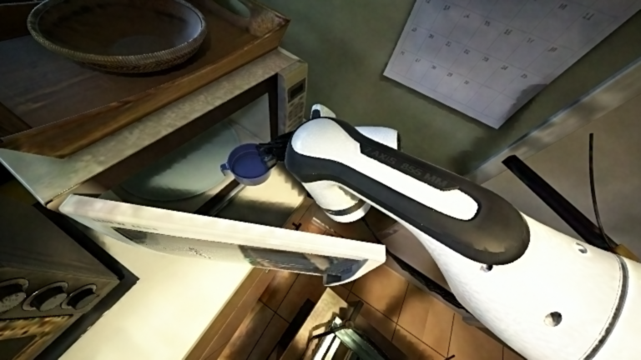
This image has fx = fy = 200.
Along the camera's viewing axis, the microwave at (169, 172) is 53.7 cm out.
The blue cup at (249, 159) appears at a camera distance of 51.9 cm.
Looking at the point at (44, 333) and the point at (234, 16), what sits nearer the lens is the point at (44, 333).
